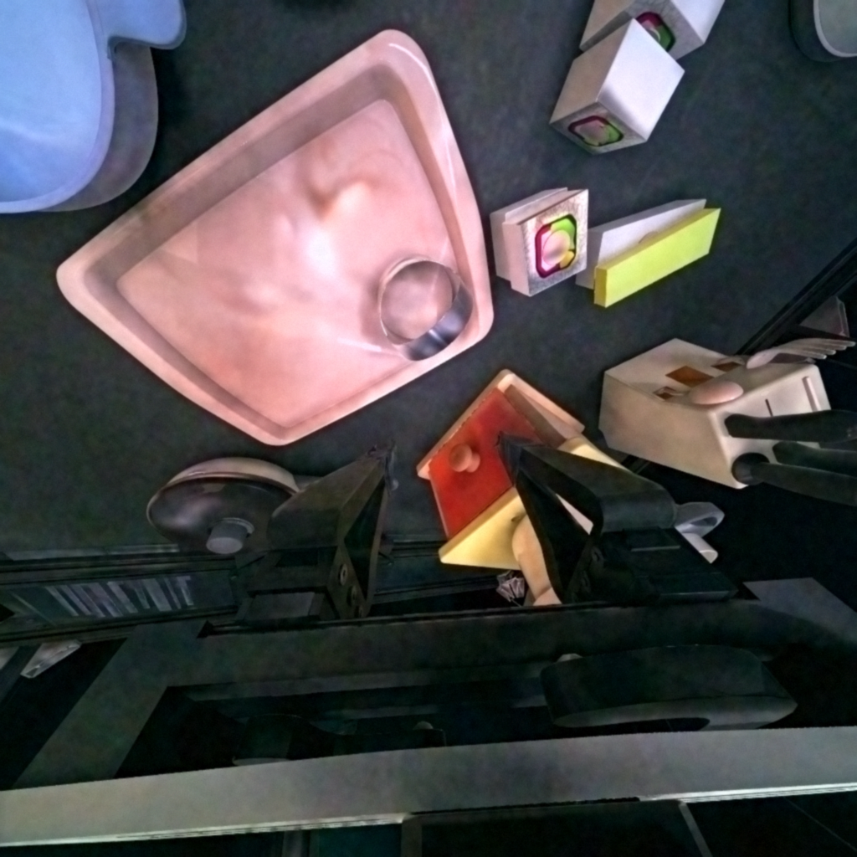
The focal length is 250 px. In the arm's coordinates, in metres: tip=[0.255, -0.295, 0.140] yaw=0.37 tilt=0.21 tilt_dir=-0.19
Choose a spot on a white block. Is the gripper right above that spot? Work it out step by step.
White block: pixel (622, 106)
Going straight down, the gripper lands at: (416, 372)
Error right in the picture ≈ 0.101 m
Error up in the picture ≈ 0.133 m
Picture right, in the arm's axes = (cos(yaw), sin(yaw)) = (cos(0.37), sin(0.37)) = (0.932, 0.362)
Picture up, in the arm's axes = (-sin(yaw), cos(yaw)) = (-0.362, 0.932)
Move = error right * picture right + error up * picture up = 0.101 * (0.932, 0.362) + 0.133 * (-0.362, 0.932) = (0.046, 0.161) m
Target = tip + move = (0.255, -0.295) + (0.046, 0.161) = (0.301, -0.134) m
Distance to move = sqrt(0.046^2 + 0.161^2) = 0.167 m
Lined up (within 0.02 m)? 0.167 >= 0.02, so no
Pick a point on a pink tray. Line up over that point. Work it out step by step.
Pink tray: pixel (213, 268)
Going straight down, the gripper lands at: (416, 372)
Error right in the picture ≈ -0.113 m
Error up in the picture ≈ 0.080 m
Picture right, in the arm's axes = (cos(yaw), sin(yaw)) = (cos(0.37), sin(0.37)) = (0.932, 0.362)
Picture up, in the arm's axes = (-sin(yaw), cos(yaw)) = (-0.362, 0.932)
Move = error right * picture right + error up * picture up = -0.113 * (0.932, 0.362) + 0.080 * (-0.362, 0.932) = (-0.134, 0.034) m
Target = tip + move = (0.255, -0.295) + (-0.134, 0.034) = (0.121, -0.261) m
Distance to move = sqrt((-0.134)^2 + 0.034^2) = 0.138 m
Already lined up (within 0.02 m)? 0.138 >= 0.02, so no
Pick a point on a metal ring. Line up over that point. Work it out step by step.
Metal ring: pixel (463, 306)
Going straight down, the gripper lands at: (416, 372)
Error right in the picture ≈ 0.018 m
Error up in the picture ≈ 0.063 m
Picture right, in the arm's axes = (cos(yaw), sin(yaw)) = (cos(0.37), sin(0.37)) = (0.932, 0.362)
Picture up, in the arm's axes = (-sin(yaw), cos(yaw)) = (-0.362, 0.932)
Move = error right * picture right + error up * picture up = 0.018 * (0.932, 0.362) + 0.063 * (-0.362, 0.932) = (-0.006, 0.065) m
Target = tip + move = (0.255, -0.295) + (-0.006, 0.065) = (0.249, -0.230) m
Distance to move = sqrt((-0.006)^2 + 0.065^2) = 0.065 m
Already lined up (within 0.02 m)? 0.065 >= 0.02, so no
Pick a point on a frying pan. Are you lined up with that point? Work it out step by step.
Frying pan: pixel (269, 470)
Going straight down, the gripper lands at: (416, 372)
Error right in the picture ≈ -0.137 m
Error up in the picture ≈ -0.066 m
Picture right, in the arm's axes = (cos(yaw), sin(yaw)) = (cos(0.37), sin(0.37)) = (0.932, 0.362)
Picture up, in the arm's axes = (-sin(yaw), cos(yaw)) = (-0.362, 0.932)
Move = error right * picture right + error up * picture up = -0.137 * (0.932, 0.362) + (-0.066) * (-0.362, 0.932) = (-0.104, -0.111) m
Target = tip + move = (0.255, -0.295) + (-0.104, -0.111) = (0.151, -0.406) m
Distance to move = sqrt((-0.104)^2 + (-0.111)^2) = 0.152 m
Lined up (within 0.02 m)? 0.152 >= 0.02, so no
